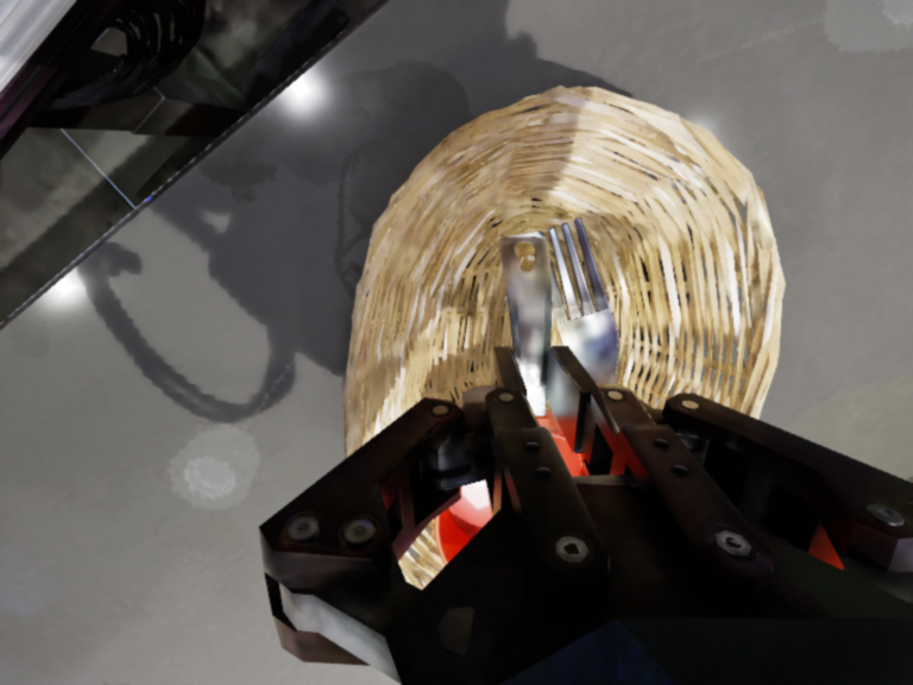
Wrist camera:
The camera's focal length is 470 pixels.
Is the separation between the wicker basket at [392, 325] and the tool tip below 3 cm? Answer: nope
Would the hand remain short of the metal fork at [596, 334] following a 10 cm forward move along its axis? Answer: nope
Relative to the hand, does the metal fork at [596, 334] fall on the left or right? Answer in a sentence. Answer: Measured against the claw, the metal fork at [596, 334] lies right.
